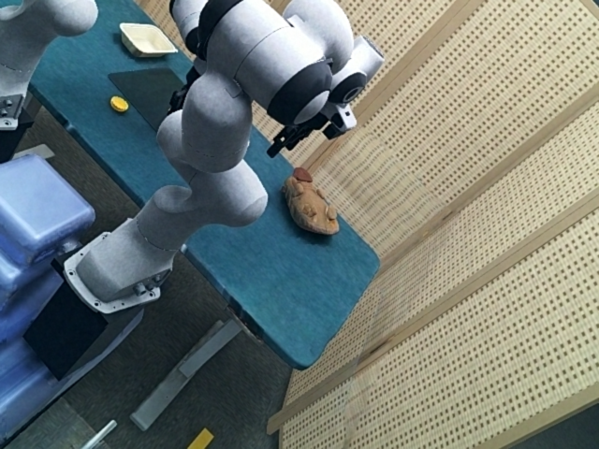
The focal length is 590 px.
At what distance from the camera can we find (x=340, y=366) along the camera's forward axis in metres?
2.088

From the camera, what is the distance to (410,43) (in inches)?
81.15

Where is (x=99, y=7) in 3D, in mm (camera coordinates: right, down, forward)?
(-645, -702, 1919)

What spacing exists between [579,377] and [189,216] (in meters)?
0.920

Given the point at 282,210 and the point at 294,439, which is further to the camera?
the point at 294,439

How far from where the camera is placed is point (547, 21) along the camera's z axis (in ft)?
6.121

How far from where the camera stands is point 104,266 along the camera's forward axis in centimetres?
116.3

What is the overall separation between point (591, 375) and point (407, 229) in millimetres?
1053

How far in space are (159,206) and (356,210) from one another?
129.7cm

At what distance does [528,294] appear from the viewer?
1543mm

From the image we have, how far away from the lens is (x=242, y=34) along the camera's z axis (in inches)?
31.48

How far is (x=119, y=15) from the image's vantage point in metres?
1.966

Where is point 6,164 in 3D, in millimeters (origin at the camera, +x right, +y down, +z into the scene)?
(-610, -126, 1237)

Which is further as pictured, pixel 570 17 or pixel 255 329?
pixel 570 17

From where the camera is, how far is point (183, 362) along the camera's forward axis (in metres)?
2.108

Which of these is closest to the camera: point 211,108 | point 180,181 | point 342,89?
point 211,108

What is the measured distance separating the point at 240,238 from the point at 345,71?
2.063ft

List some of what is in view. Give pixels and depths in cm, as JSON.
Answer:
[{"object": "white tray", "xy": [138, 40], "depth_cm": 193.7}, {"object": "brown plush capybara", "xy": [306, 202], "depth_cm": 178.7}]
